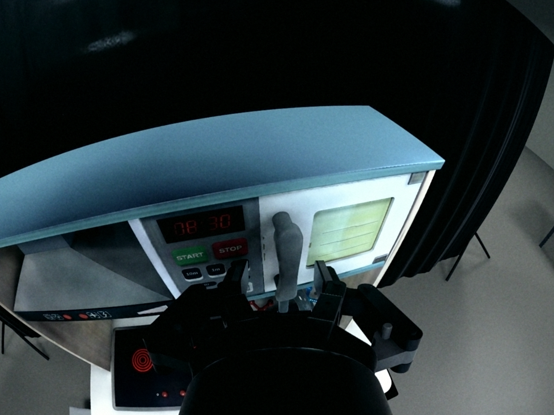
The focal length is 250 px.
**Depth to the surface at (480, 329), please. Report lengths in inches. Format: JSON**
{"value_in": 42.5}

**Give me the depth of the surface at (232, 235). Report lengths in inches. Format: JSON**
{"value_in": 7.1}

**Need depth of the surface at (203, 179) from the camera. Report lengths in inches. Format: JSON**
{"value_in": 6.2}

